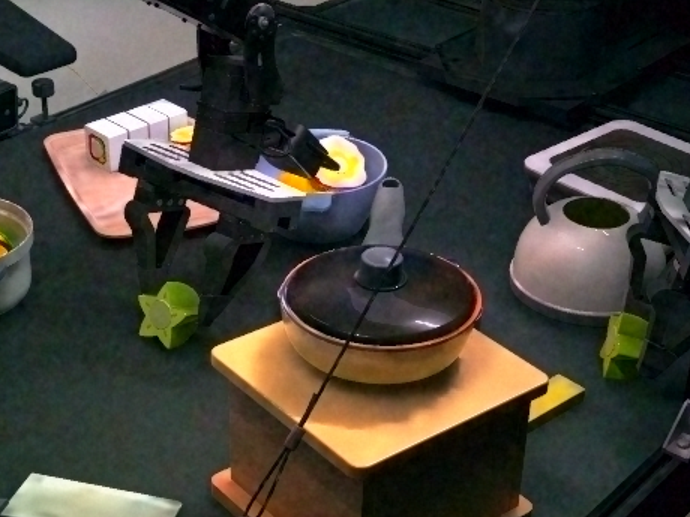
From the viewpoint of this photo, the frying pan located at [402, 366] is 0.828m away.
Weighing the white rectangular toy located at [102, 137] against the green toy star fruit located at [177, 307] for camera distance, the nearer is the green toy star fruit.
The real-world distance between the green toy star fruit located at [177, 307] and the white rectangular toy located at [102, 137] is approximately 0.299m.
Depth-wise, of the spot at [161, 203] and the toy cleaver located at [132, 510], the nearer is the toy cleaver located at [132, 510].
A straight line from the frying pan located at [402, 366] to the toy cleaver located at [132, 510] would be 0.210m long.
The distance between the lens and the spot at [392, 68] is 1.574m.
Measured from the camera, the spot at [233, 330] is 1.105m away.
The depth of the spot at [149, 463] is 0.959m.
